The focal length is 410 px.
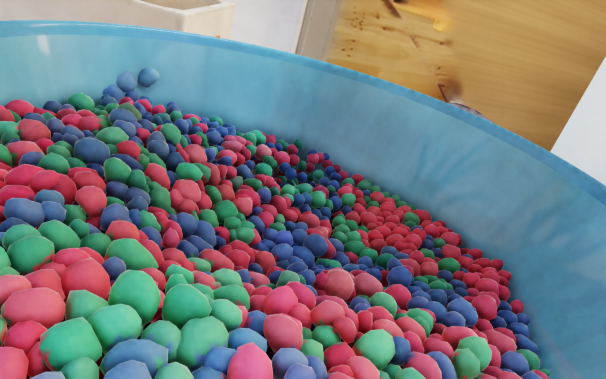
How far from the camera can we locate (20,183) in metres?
0.08

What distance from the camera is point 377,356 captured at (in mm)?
66

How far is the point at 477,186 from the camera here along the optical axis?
14.7 cm

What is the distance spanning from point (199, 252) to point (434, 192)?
99 mm

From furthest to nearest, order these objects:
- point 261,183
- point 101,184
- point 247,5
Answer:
point 247,5
point 261,183
point 101,184

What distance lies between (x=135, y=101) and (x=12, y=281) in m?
0.10

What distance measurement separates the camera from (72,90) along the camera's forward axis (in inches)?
5.10

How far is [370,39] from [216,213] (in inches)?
72.90

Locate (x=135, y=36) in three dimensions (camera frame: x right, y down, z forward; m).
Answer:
(-0.060, -0.054, 0.147)

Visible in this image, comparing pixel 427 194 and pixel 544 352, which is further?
pixel 427 194

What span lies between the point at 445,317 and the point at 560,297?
0.04 metres

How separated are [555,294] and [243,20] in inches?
63.63

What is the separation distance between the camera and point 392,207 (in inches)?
6.12

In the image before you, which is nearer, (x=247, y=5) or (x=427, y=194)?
(x=427, y=194)

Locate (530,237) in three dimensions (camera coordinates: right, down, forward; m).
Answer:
(0.068, 0.014, 0.124)

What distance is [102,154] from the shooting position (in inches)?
3.83

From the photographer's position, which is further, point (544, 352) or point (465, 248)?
point (465, 248)

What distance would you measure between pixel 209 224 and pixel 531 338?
0.274 ft

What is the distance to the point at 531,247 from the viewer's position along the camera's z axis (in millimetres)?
122

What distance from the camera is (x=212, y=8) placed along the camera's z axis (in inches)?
11.34

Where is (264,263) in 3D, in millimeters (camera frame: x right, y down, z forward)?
(-10, 19, 108)

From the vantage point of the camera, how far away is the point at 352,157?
176 millimetres

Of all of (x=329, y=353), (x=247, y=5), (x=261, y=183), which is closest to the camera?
(x=329, y=353)
